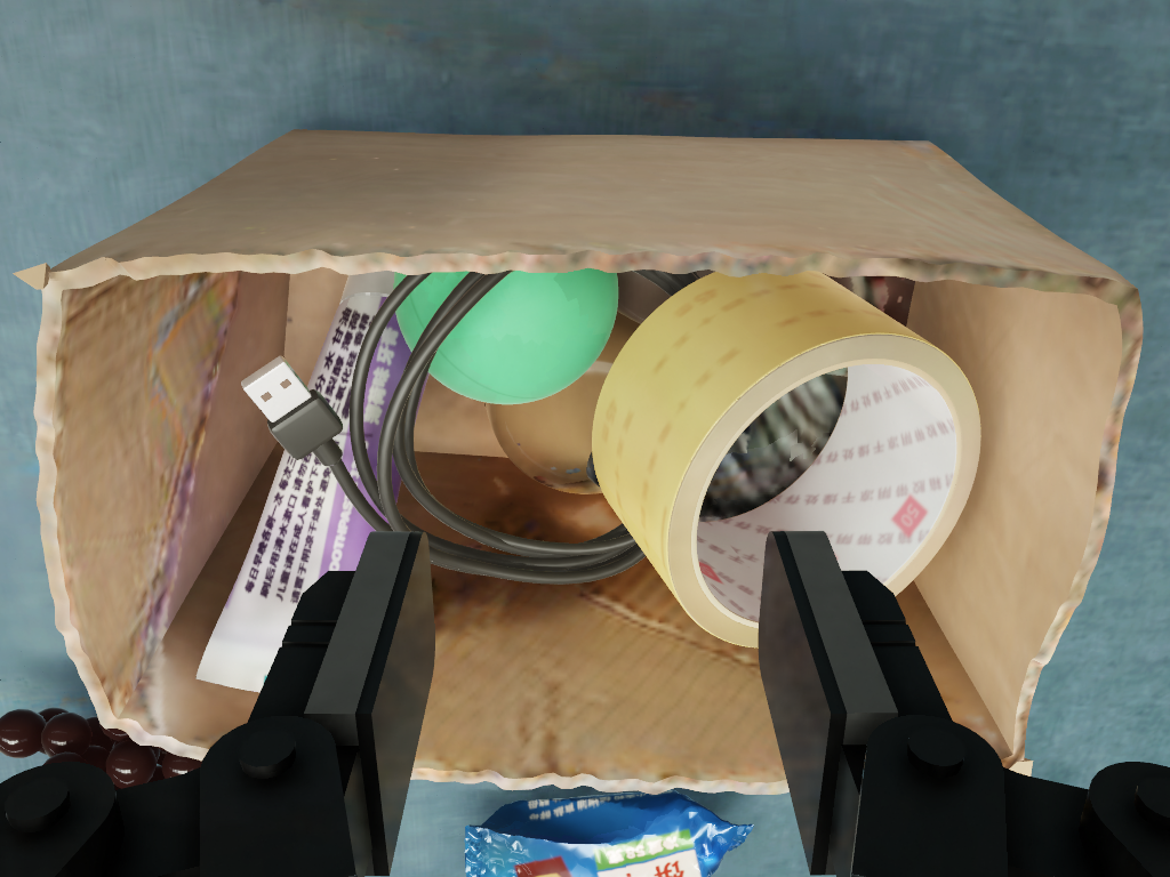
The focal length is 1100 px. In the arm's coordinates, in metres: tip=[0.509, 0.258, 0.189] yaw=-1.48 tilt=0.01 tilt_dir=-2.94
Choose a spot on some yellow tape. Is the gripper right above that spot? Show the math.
Yellow tape: pixel (654, 433)
Where the gripper would land: (590, 232)
Offset right in the image ~ 0.016 m
Offset up in the image ~ -0.039 m
Image right, in the arm's axes = (cos(yaw), sin(yaw)) = (cos(-1.48), sin(-1.48)) = (0.091, -0.996)
Image up, in the arm's axes = (-sin(yaw), cos(yaw)) = (0.996, 0.091)
Move = offset right * image right + offset up * image up = 0.016 * (0.091, -0.996) + (-0.039) * (0.996, 0.091) = (-0.037, -0.019) m
New position = tip + move = (0.509, 0.258) + (-0.037, -0.019) = (0.472, 0.239) m
Distance to move = sqrt((-0.037)**2 + (-0.019)**2) = 0.042 m
Lined up (within 0.02 m)? 0.042 >= 0.02, so no
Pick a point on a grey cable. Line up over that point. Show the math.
Grey cable: pixel (583, 562)
Where the gripper would land: (590, 232)
Offset right in the image ~ -0.002 m
Offset up in the image ~ -0.100 m
Image right, in the arm's axes = (cos(yaw), sin(yaw)) = (cos(-1.48), sin(-1.48)) = (0.091, -0.996)
Image up, in the arm's axes = (-sin(yaw), cos(yaw)) = (0.996, 0.091)
Move = offset right * image right + offset up * image up = -0.002 * (0.091, -0.996) + (-0.100) * (0.996, 0.091) = (-0.100, -0.007) m
New position = tip + move = (0.509, 0.258) + (-0.100, -0.007) = (0.409, 0.251) m
Distance to move = sqrt((-0.100)**2 + (-0.007)**2) = 0.100 m
Lined up to begin with (within 0.02 m)? 0.100 >= 0.02, so no
